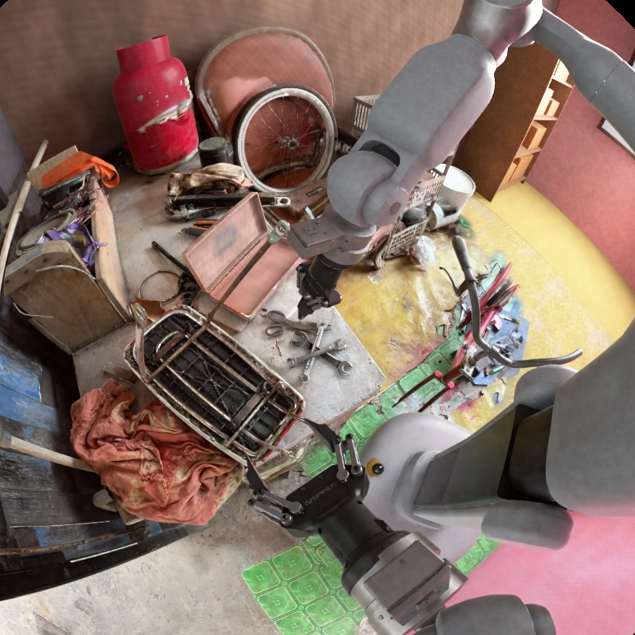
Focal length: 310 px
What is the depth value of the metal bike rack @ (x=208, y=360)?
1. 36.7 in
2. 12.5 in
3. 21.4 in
3. 21.4 in
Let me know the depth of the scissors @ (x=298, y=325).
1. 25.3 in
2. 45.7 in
1. 25.3 in
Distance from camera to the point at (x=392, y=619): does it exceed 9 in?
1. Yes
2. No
2. No
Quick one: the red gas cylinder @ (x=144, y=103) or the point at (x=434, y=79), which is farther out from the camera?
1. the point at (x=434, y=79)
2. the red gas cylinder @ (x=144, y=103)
2. the red gas cylinder @ (x=144, y=103)
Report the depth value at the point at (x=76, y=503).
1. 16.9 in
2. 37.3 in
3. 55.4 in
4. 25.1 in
1. 16.9 in
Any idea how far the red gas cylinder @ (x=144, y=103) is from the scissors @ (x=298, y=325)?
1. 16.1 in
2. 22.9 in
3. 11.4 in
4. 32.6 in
4. 32.6 in
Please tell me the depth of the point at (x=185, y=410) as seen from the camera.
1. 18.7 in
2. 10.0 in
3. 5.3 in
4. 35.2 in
1. 18.7 in
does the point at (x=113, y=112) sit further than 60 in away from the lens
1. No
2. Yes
1. No
